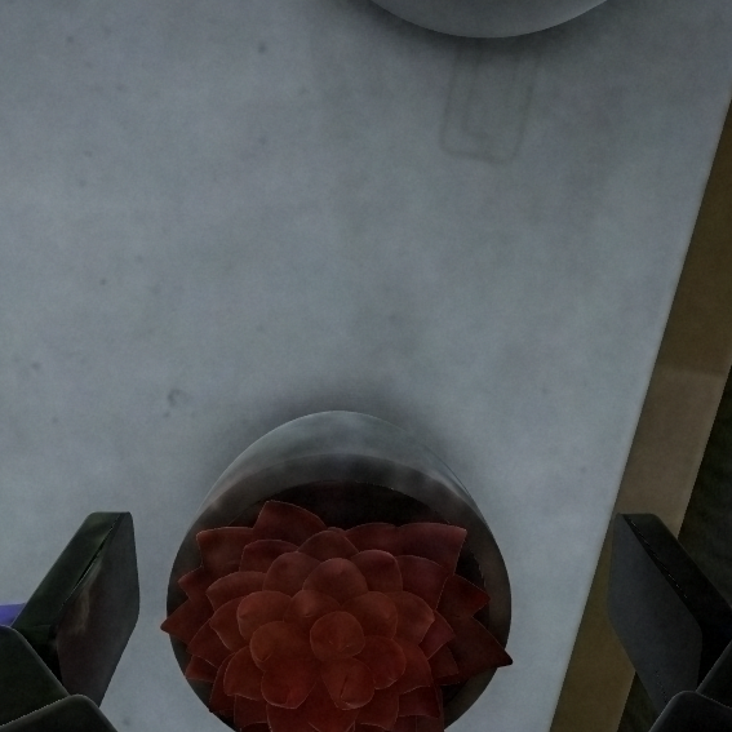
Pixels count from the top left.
camera range gap the spot at pixel <659, 194> over the red succulent at <337, 610>: 5.0 centimetres.
distance camera to the spot at pixel <214, 207>: 17.2 centimetres.
camera proximity the spot at pixel <353, 540> vs the spot at pixel <529, 325>: The spot at pixel <353, 540>.
the spot at pixel <500, 162> z distance from camera: 17.2 centimetres.
the spot at pixel <233, 491> range from camera: 13.3 centimetres.
viewer distance to the spot at pixel <639, 103>: 17.0 centimetres.
